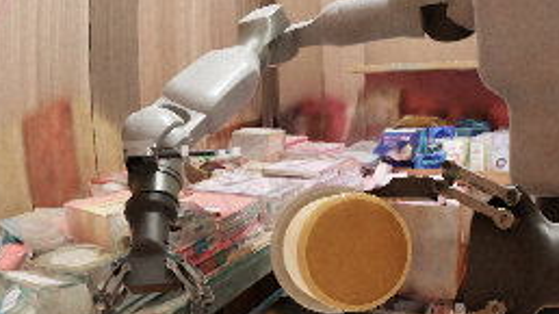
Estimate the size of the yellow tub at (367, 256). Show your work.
Physical size: about 8.5 cm
Edge pixels: (283, 252), (411, 252)
Size in pixels = 411 - 283 = 128 px
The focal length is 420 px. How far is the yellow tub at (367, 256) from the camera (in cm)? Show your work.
Depth = focal length * physical size / size in pixels = 420 * 8.5 / 128 = 27.9 cm
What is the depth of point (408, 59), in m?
2.08
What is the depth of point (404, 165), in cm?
167.4
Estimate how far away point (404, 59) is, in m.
2.08
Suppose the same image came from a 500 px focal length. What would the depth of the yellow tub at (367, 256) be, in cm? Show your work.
Depth = focal length * physical size / size in pixels = 500 * 8.5 / 128 = 33.2 cm
